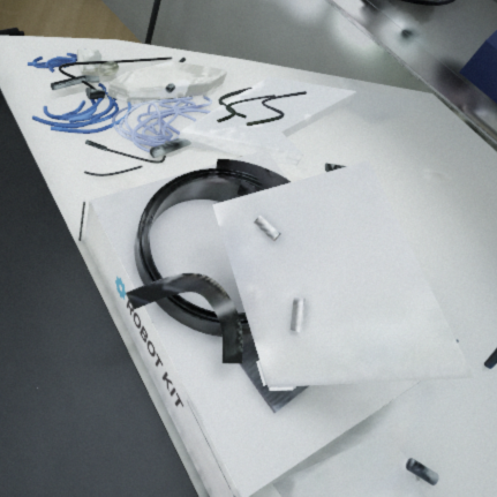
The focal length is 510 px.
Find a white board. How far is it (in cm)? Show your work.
Pixel: (361, 270)
Edges: (308, 177), (371, 382)
Size in the image = √((371 − 308)² + (382 − 177)²) = 214 px
Actual size ≈ 23.4 cm
Distance from the camera = focal length × actual size ÷ size in the image = 510 × 23.4 ÷ 214 = 55.8 cm
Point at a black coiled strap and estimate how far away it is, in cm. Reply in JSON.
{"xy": [202, 182], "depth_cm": 72.5}
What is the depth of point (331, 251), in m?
0.569
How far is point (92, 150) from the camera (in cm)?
90.3
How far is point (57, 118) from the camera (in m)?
0.919
